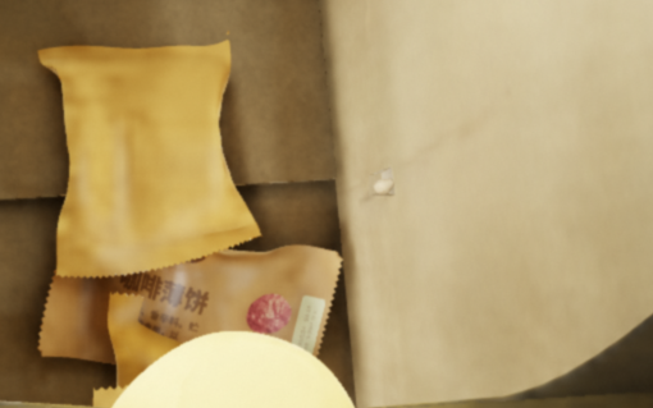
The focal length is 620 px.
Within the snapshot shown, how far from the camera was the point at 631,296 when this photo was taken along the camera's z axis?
11.2 cm

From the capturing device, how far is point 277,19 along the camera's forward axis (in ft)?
0.785

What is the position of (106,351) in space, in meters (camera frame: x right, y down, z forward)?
(-0.077, 0.052, 0.208)

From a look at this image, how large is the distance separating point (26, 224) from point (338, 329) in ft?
0.407

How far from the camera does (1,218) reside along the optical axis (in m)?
0.206

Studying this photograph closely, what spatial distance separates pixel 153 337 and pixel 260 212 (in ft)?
0.207

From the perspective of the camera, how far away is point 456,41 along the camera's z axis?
0.155 meters

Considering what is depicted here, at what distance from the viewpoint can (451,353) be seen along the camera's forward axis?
172mm

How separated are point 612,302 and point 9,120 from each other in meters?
0.189

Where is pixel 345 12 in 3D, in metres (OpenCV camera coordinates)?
(0.006, -0.069, 0.224)

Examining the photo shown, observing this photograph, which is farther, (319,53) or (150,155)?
(319,53)

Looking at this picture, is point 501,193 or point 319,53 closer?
point 501,193

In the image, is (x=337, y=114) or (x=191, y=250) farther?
(x=337, y=114)

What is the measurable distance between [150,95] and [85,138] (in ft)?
0.093

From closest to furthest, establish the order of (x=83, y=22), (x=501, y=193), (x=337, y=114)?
1. (x=501, y=193)
2. (x=83, y=22)
3. (x=337, y=114)

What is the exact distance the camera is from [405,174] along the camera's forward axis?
0.617ft

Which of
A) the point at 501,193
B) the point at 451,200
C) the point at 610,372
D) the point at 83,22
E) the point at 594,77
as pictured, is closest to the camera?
the point at 610,372

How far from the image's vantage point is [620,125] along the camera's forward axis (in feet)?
0.361

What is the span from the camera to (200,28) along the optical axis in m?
0.229

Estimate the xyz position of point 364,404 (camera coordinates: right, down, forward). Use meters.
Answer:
(0.014, 0.077, 0.237)

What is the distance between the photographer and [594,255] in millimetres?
119

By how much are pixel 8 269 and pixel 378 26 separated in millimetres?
150

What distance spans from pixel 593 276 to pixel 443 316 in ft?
0.196
